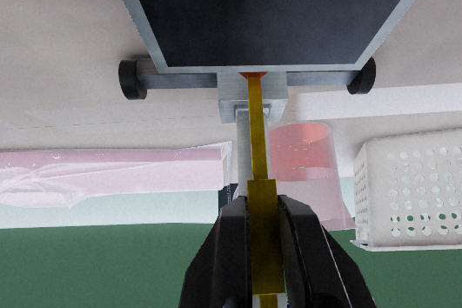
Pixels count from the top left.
the pink pack at (170, 169) horizontal offset from tool tip: left 10.9 cm
fingertips → the white plastic basket at (445, 158): 31.8 cm
